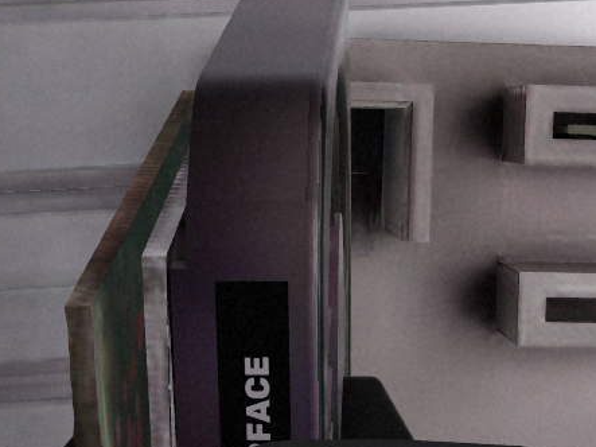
> Please tell me the depth of the gpu at (233, 263) as seen from the camera. Use a full sentence.
The gpu at (233, 263) sits 10.2 centimetres from the camera.
> Could you estimate how far the point at (152, 438) is from the camera? Use a full sentence.
The point at (152, 438) is at a depth of 10.6 centimetres.
> How distant is the point at (460, 108) from the gpu at (233, 263)? Use a full sentence.
The gpu at (233, 263) and the point at (460, 108) sit about 23.4 centimetres from each other.
> Depth estimate for the point at (576, 42), please. Use a full sentence.
The range from the camera to the point at (576, 42) is 33.9 centimetres.
> Q: distance between the point at (409, 341) and the point at (240, 181)? Use a full sentence.
The 3D distance between the point at (409, 341) and the point at (240, 181) comes to 23.4 centimetres.
